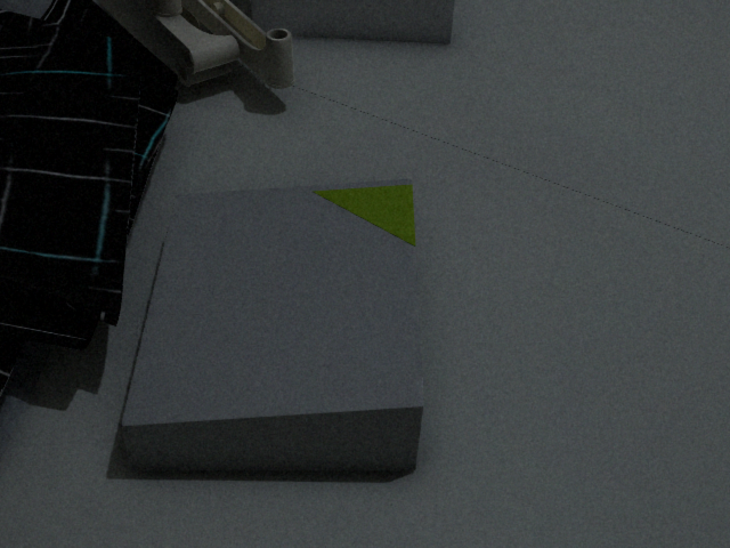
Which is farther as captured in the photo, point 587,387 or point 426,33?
point 426,33

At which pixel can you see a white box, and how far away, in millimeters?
[308,289], 417 millimeters

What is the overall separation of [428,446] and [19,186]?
0.770ft

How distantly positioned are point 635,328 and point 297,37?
0.321 meters

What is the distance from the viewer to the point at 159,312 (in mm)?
414

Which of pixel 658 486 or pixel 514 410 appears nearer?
pixel 658 486

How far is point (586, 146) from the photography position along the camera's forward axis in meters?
0.570

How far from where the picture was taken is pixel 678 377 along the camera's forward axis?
43.8cm

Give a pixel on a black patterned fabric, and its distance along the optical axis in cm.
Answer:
[30,120], 50.8 cm

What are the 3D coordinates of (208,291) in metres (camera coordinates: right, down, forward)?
(-0.069, 0.008, 0.421)

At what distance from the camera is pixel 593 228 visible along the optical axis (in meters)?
0.514

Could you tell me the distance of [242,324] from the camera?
40.4cm

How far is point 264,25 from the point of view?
0.645 meters

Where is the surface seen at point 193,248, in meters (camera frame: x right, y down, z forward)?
(-0.079, -0.012, 0.443)

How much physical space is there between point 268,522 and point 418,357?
0.087m

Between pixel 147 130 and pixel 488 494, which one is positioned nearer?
pixel 488 494

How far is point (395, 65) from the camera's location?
0.630 meters

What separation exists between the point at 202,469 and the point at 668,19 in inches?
19.44

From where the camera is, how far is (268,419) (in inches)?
14.51
